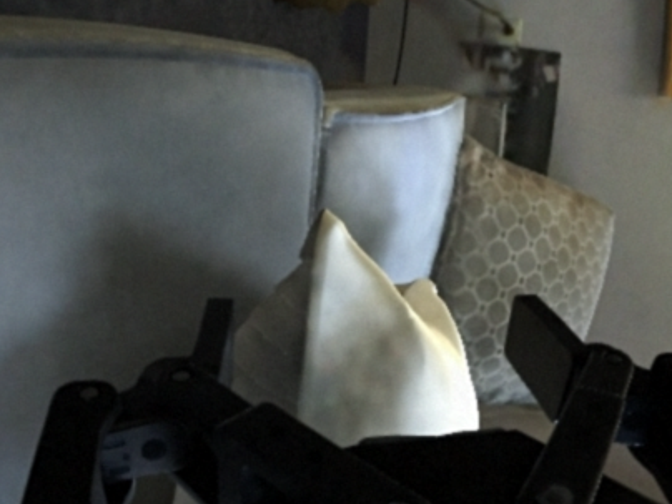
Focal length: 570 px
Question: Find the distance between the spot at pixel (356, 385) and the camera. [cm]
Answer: 15.0cm.

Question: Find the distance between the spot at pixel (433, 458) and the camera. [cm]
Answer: 9.7cm.

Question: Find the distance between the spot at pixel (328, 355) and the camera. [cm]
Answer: 14.7cm.

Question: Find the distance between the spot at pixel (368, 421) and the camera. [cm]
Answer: 15.2cm.

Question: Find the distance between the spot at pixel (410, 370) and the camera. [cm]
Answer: 16.5cm.

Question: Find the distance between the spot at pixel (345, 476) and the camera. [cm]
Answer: 8.2cm.

